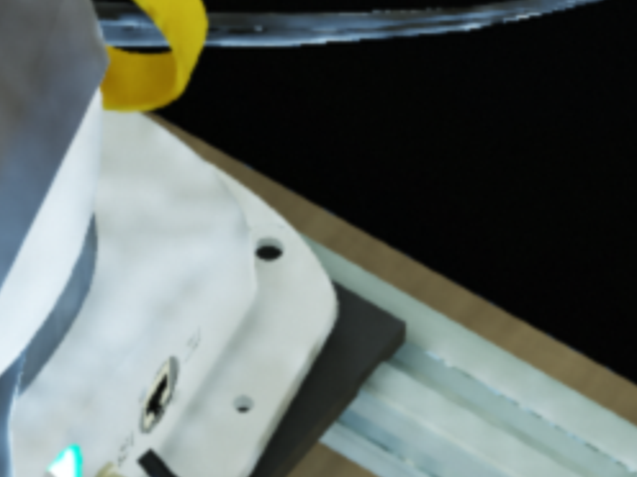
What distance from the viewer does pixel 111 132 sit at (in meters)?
1.49

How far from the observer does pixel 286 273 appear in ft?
5.08

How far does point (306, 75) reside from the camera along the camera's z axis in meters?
1.66

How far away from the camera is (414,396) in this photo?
1.54 meters

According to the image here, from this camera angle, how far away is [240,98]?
1.65 m

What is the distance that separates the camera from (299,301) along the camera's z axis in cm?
154.4

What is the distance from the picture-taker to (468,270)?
161.3 centimetres

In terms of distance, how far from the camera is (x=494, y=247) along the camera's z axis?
161.8 centimetres

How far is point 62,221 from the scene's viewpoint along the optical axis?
912mm

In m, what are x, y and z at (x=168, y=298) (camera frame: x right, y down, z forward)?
(-0.041, 0.016, 1.464)
